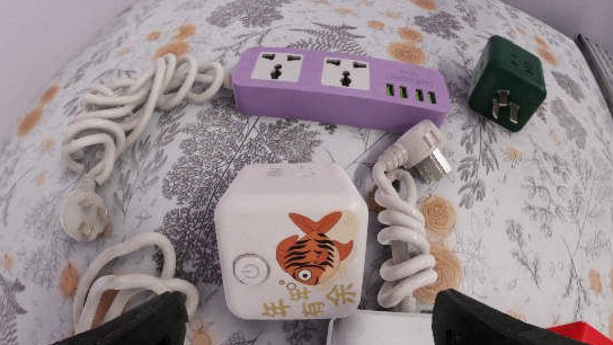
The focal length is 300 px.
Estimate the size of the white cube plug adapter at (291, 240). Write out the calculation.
True size ≈ 7.0 cm
Opposite edges: (291, 163), (291, 319)
Apparent size = 319 − 163 = 156 px
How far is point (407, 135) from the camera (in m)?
0.179
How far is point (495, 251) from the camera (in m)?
0.172
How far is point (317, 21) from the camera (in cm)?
29.0
